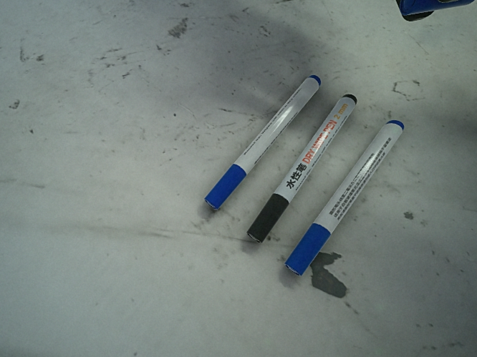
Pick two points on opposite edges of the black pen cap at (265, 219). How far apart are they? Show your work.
Physical size: about 3.5 cm
Endpoints: (253, 238), (282, 196)
Apparent size = sqrt((282 - 253)^2 + (238 - 196)^2) = 51 px
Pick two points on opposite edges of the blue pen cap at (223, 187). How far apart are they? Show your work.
Physical size: about 3.5 cm
Endpoints: (209, 205), (241, 168)
Apparent size = sqrt((241 - 209)^2 + (205 - 168)^2) = 49 px
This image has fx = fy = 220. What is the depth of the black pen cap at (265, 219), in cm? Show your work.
Depth = focal length * physical size / apparent size = 220 * 3.5 / 51 = 15.1 cm
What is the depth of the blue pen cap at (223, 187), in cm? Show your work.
Depth = focal length * physical size / apparent size = 220 * 3.5 / 49 = 15.7 cm
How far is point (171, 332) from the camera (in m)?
0.148
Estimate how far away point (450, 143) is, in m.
0.171
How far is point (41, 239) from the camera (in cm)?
17.2
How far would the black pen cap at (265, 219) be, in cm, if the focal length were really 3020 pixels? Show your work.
Depth = focal length * physical size / apparent size = 3020 * 3.5 / 51 = 207.3 cm
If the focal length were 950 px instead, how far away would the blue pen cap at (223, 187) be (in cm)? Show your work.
Depth = focal length * physical size / apparent size = 950 * 3.5 / 49 = 67.9 cm
